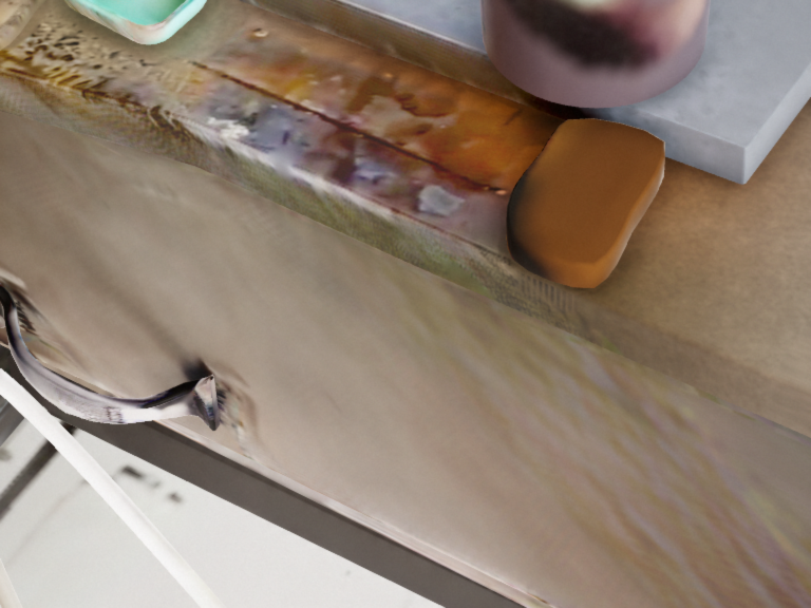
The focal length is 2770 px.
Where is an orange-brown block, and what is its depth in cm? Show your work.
Location: (577, 215)
Endpoints: (528, 167), (635, 227)
Size in pixels = sqrt((635 - 528)^2 + (227 - 167)^2) = 123 px
True size ≈ 4.0 cm
Depth = focal length * true size / size in pixels = 2770 * 4.0 / 123 = 90.1 cm
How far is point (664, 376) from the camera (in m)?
0.89
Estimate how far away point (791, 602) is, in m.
0.93
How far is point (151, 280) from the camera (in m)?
1.02
